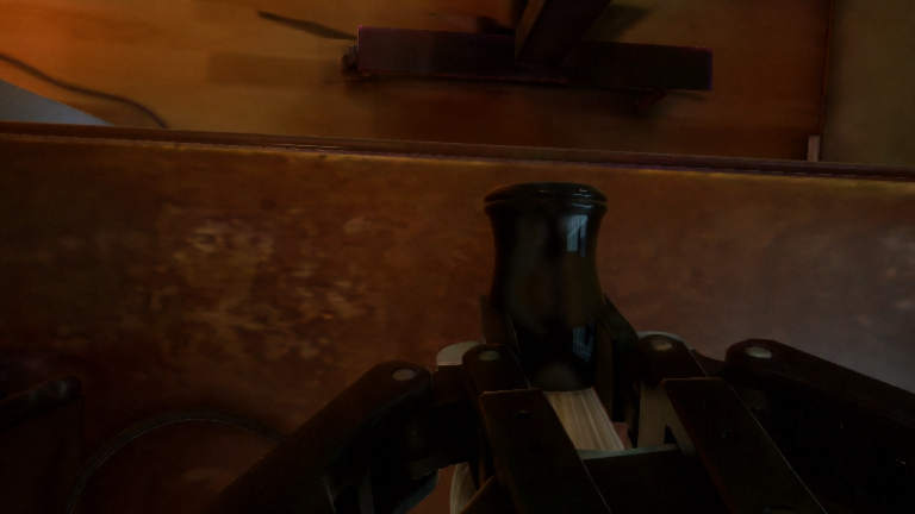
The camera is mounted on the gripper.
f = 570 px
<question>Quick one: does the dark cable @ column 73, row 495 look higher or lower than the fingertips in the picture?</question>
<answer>lower</answer>
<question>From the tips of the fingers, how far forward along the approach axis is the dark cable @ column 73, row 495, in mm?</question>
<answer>around 21 mm</answer>
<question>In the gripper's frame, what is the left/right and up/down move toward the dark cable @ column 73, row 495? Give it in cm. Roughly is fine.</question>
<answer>left: 16 cm / down: 7 cm</answer>
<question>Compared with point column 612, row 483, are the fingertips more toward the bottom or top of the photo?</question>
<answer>top</answer>
